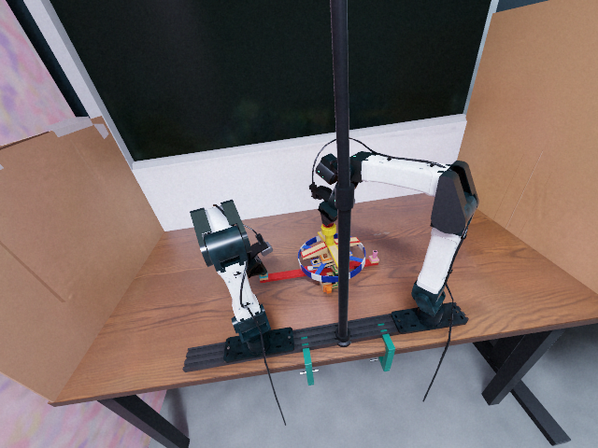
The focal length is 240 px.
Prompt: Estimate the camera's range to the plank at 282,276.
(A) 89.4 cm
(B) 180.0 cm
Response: A

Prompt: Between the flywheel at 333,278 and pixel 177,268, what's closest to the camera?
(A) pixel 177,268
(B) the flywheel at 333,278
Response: B

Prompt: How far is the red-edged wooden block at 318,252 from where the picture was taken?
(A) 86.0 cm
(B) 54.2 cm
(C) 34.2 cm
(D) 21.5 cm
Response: A

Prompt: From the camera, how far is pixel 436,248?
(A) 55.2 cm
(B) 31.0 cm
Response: A

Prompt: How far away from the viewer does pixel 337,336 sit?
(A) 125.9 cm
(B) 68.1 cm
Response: B

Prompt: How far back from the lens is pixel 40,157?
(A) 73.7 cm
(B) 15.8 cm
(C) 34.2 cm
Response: A

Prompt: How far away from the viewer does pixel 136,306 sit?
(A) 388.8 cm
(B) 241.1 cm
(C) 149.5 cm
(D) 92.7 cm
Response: D

